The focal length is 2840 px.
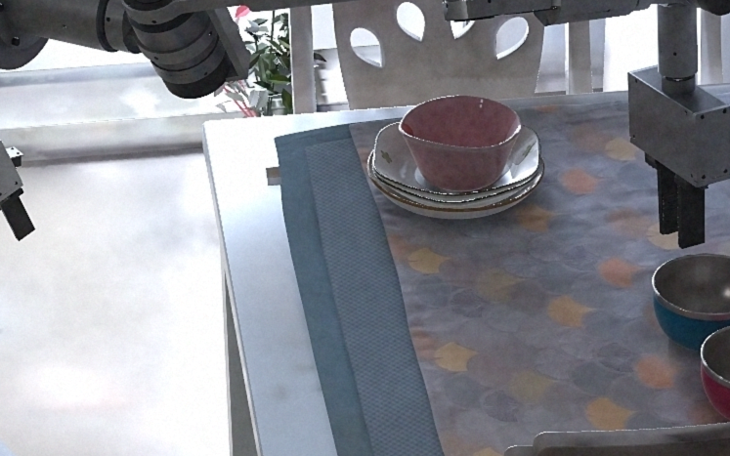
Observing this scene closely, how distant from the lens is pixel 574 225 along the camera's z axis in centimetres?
326.0

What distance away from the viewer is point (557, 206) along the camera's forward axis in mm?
3294

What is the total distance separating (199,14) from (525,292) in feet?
1.75

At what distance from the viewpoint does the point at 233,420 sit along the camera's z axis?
11.899 ft

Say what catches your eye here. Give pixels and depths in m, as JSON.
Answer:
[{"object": "blue steel bowl", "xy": [708, 295], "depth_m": 3.088}]

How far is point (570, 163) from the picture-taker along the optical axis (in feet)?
11.07

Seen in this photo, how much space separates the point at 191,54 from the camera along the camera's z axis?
2864 millimetres

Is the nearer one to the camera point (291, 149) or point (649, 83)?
point (649, 83)

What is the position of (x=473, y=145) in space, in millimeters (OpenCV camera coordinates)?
(128, -97, 3353)

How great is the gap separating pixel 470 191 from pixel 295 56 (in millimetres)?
403

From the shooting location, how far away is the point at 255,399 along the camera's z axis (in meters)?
2.98

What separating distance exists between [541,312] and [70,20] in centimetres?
61.4

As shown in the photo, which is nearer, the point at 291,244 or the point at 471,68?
the point at 291,244

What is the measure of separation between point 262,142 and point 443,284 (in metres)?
0.40

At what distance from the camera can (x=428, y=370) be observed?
3.00 meters

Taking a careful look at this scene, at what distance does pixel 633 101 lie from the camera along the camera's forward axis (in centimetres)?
304.8

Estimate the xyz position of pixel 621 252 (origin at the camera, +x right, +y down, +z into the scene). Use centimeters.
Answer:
(28.9, 2.8, 320.7)

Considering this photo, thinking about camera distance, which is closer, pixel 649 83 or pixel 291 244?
pixel 649 83
